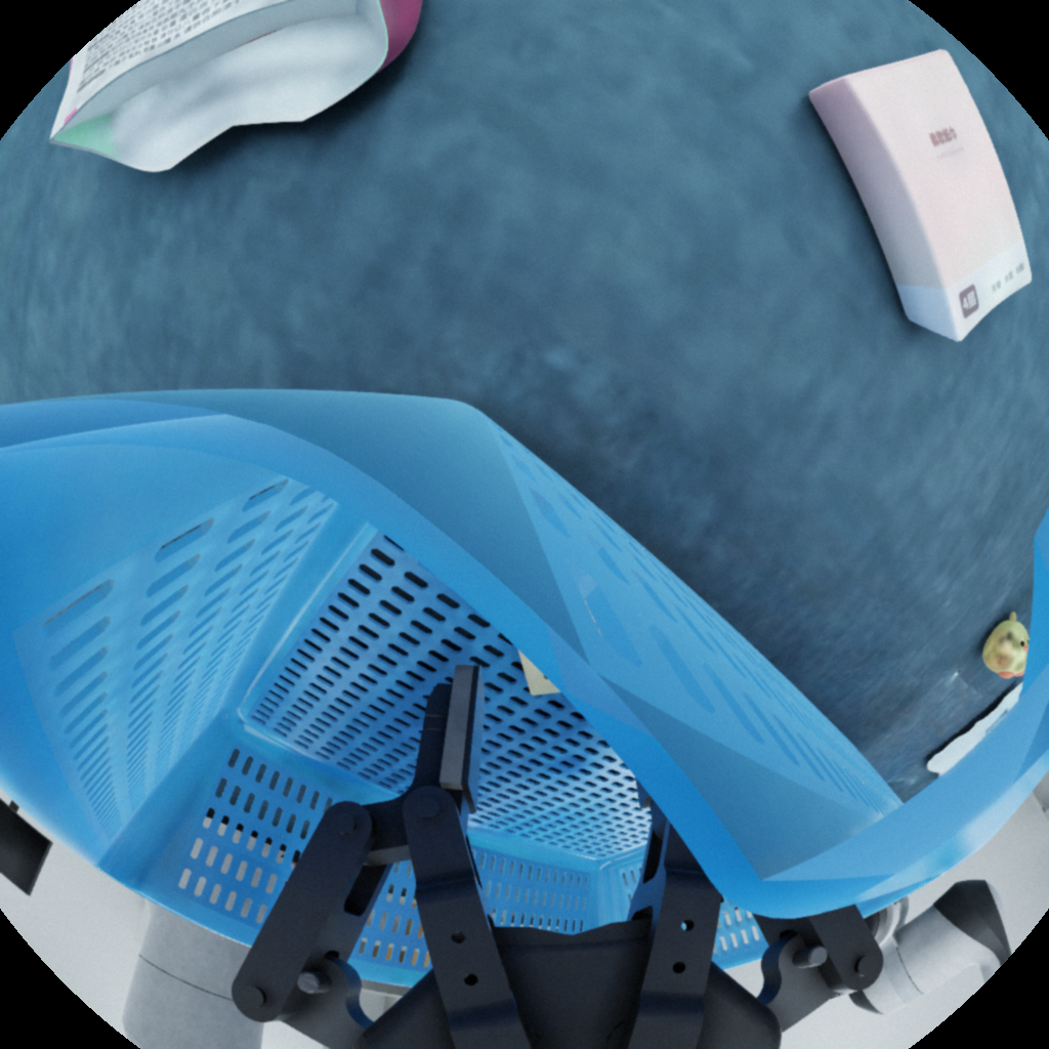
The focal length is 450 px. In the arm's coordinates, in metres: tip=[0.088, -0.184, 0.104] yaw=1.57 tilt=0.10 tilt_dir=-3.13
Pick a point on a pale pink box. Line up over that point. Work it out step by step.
Pale pink box: pixel (913, 209)
Spot straight below the gripper: (555, 670)
Error right in the picture ≈ 0.083 m
Error up in the picture ≈ 0.139 m
Picture right, in the arm's axes = (cos(yaw), sin(yaw)) = (cos(1.57), sin(1.57)) = (0.001, 1.000)
Picture up, in the arm's axes = (-sin(yaw), cos(yaw)) = (-1.000, 0.001)
Move = error right × picture right + error up × picture up = 0.083 × (0.001, 1.000) + 0.139 × (-1.000, 0.001) = (-0.139, 0.083) m
Goal = tip + move = (0.088, -0.184) + (-0.139, 0.083) = (-0.051, -0.101) m
Length of the move = √((-0.139)² + 0.083²) = 0.162 m
Lined up before moving (within 0.02 m)? 0.162 ≥ 0.02, so no
